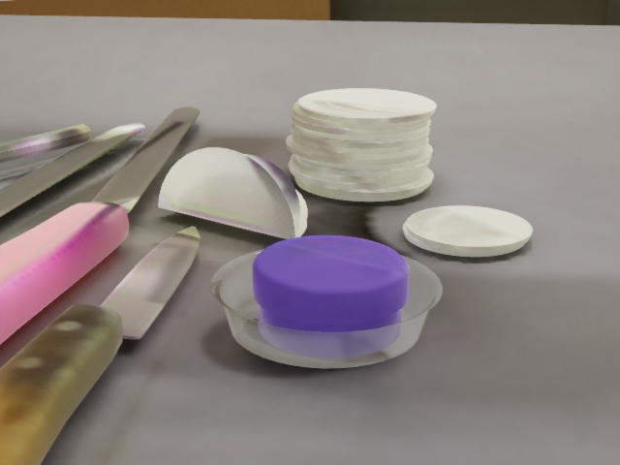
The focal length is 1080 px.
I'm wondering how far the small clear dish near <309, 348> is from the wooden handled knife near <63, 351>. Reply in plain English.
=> A string stretched from the wooden handled knife near <63, 351> to the small clear dish near <309, 348> would measure 5.7 centimeters.
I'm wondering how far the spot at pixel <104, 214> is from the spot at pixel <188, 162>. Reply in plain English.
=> A string stretched from the spot at pixel <188, 162> to the spot at pixel <104, 214> would measure 4.1 centimeters.
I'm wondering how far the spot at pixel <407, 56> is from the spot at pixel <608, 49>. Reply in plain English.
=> A string stretched from the spot at pixel <608, 49> to the spot at pixel <407, 56> would measure 13.7 centimeters.
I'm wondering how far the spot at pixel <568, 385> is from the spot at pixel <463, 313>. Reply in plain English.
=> A string stretched from the spot at pixel <463, 313> to the spot at pixel <568, 385> would measure 4.6 centimeters.
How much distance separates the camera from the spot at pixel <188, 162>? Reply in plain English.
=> From the look of it, the spot at pixel <188, 162> is 35.8 centimeters from the camera.
